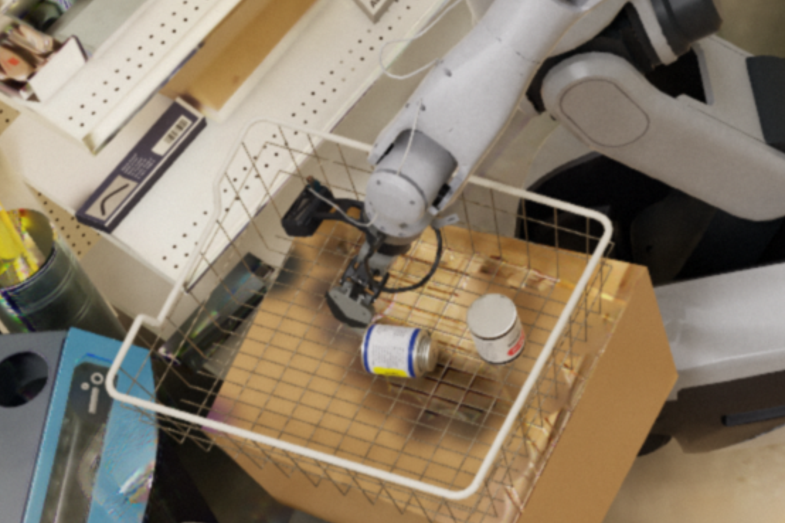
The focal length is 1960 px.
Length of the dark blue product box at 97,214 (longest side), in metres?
0.27m
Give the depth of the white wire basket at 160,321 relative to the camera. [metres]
2.63m
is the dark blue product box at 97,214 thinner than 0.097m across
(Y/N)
Y
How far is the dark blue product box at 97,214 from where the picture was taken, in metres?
3.24m
